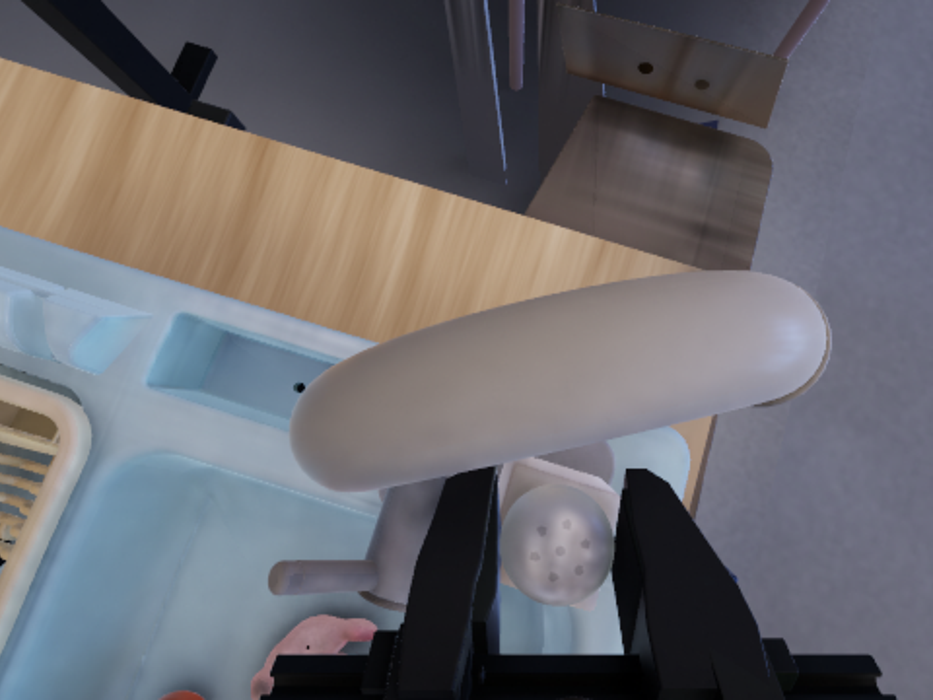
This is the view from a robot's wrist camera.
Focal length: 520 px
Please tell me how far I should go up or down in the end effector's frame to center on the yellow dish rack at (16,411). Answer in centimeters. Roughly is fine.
6 down
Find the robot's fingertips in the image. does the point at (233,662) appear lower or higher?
lower
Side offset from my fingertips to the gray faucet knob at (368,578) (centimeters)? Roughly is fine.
5 left
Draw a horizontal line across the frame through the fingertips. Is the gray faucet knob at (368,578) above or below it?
below
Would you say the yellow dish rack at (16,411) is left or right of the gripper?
left
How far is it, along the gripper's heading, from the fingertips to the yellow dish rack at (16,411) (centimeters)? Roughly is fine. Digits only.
11
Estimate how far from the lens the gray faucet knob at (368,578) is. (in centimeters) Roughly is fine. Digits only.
15
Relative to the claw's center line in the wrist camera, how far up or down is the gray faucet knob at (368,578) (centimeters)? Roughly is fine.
4 down
